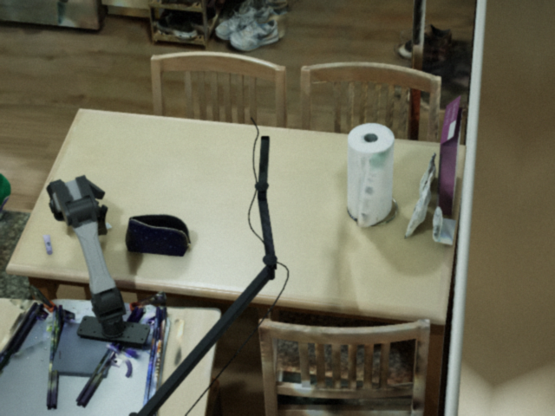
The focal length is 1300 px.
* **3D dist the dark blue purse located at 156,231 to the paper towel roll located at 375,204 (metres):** 0.7
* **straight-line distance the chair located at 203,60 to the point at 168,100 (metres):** 1.2
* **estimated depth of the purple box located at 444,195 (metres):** 3.9
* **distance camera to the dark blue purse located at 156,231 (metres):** 3.8
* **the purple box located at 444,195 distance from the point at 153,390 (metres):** 1.1
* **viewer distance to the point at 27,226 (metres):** 4.0
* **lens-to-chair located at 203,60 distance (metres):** 4.5
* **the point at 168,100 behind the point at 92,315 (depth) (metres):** 1.9
